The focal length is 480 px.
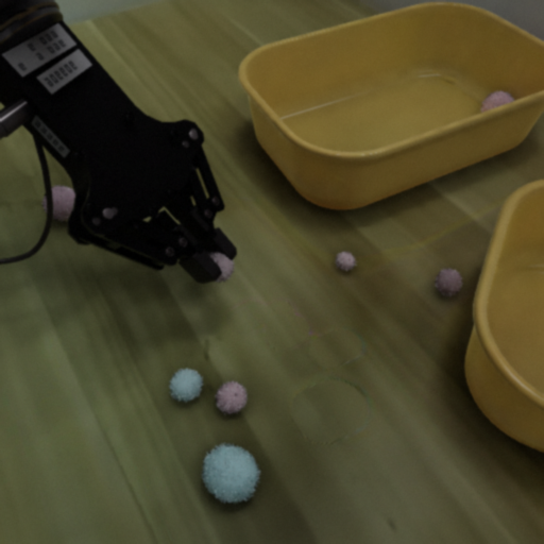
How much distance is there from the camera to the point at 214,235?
27.1 cm

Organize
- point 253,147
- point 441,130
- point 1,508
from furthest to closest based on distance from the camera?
point 253,147 → point 441,130 → point 1,508

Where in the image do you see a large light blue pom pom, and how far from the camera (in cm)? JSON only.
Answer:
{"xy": [226, 464], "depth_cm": 23.2}

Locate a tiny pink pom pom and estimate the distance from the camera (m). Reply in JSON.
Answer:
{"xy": [346, 259], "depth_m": 0.329}

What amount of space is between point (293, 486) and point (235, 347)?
3.49 inches

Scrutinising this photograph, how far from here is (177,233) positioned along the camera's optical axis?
0.260 meters

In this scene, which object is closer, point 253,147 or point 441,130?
point 441,130

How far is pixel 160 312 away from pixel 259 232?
97 millimetres

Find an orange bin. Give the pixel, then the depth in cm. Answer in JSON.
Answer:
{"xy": [388, 73], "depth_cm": 47.4}

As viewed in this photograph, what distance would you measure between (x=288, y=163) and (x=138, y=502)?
0.246m

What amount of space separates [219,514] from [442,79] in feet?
1.457

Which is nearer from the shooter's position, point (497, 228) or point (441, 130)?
point (497, 228)

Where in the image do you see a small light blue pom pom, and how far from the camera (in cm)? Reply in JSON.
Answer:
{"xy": [186, 377], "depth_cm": 26.9}

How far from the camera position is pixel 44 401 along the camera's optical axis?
0.280 meters

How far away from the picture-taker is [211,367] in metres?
0.292

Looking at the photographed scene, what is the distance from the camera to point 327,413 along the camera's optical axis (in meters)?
0.272

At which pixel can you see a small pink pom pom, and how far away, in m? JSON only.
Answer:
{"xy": [225, 264], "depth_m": 0.273}

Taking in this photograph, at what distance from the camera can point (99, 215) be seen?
22.7 centimetres

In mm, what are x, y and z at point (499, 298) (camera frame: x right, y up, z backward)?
(151, -17, -316)

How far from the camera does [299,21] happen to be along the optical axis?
0.572 m

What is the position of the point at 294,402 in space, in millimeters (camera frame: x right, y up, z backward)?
(13, -76, -277)

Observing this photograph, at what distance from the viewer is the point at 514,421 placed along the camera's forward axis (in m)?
0.239
